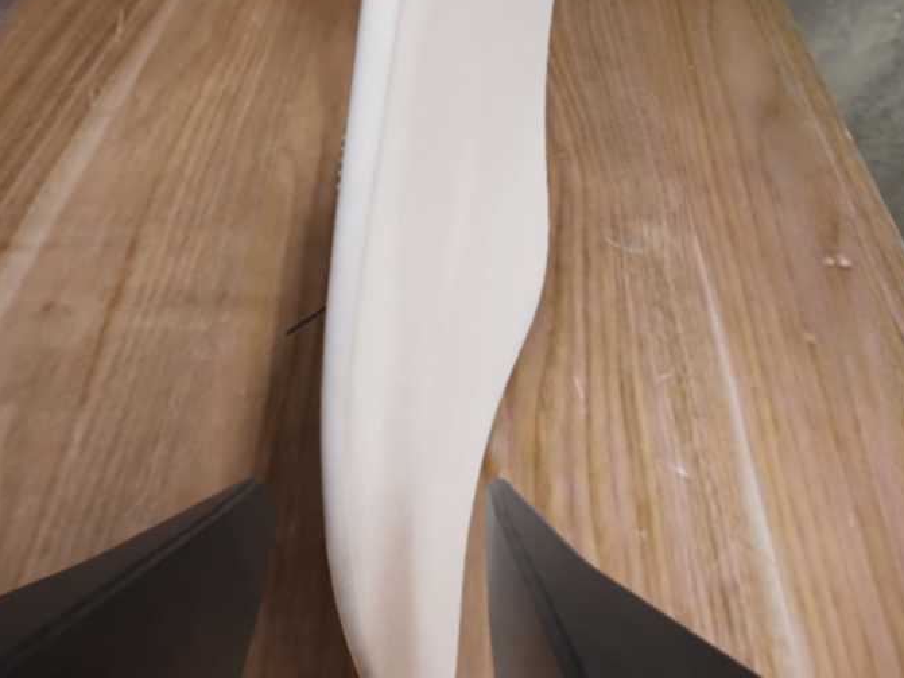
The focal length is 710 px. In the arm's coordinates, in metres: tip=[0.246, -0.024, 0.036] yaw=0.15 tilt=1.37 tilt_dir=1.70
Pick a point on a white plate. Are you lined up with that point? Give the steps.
White plate: pixel (461, 233)
Spot straight below the gripper: (373, 546)
Error right in the picture ≈ 0.020 m
Error up in the picture ≈ 0.103 m
Picture right, in the arm's axes = (cos(yaw), sin(yaw)) = (cos(0.15), sin(0.15)) = (0.989, 0.149)
Picture up, in the arm's axes = (-sin(yaw), cos(yaw)) = (-0.149, 0.989)
Move = error right × picture right + error up × picture up = 0.020 × (0.989, 0.149) + 0.103 × (-0.149, 0.989) = (0.004, 0.105) m
Goal = tip + move = (0.246, -0.024) + (0.004, 0.105) = (0.250, 0.081) m
Length of the move = √(0.004² + 0.105²) = 0.105 m
Lined up (within 0.02 m)? 0.105 ≥ 0.02, so no
